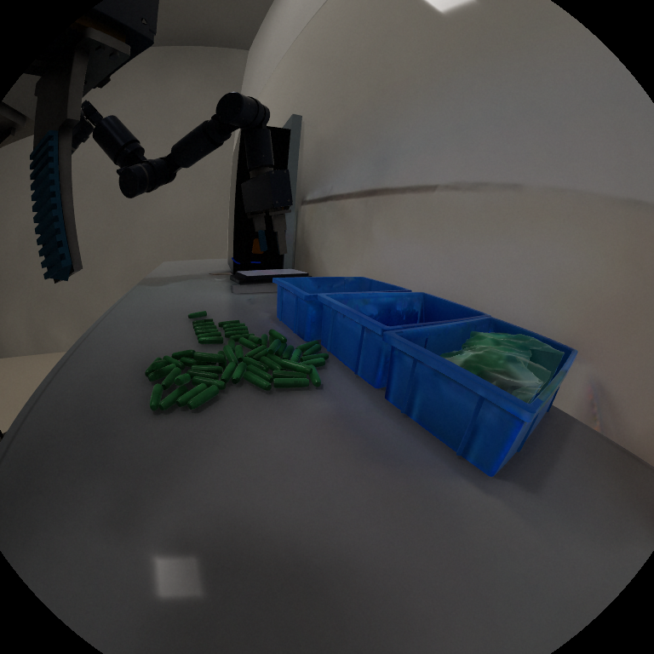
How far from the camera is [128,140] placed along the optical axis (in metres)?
0.409

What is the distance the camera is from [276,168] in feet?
2.002

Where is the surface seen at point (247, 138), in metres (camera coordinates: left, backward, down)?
(0.164, -0.452, -0.388)

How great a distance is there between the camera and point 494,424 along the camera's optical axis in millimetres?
103

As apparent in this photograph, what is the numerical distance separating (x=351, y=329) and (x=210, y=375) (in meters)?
0.109

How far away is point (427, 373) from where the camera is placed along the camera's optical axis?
0.140 metres

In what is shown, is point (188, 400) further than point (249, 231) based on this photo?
No

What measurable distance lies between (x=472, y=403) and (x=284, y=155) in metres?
0.711

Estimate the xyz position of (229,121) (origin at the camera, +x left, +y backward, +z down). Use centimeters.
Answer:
(17.9, -38.0, -37.8)

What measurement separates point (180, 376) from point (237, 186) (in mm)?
588

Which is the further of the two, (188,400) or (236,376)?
(236,376)

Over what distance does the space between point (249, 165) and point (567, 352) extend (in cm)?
59.6

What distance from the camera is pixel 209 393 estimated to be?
15.6cm

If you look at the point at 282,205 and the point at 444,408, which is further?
the point at 282,205

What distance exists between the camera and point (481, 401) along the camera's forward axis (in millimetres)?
108

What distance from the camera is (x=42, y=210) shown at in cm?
4.5

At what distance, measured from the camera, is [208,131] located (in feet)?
1.393

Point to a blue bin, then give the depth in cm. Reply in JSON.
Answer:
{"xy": [345, 326], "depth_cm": 21.6}
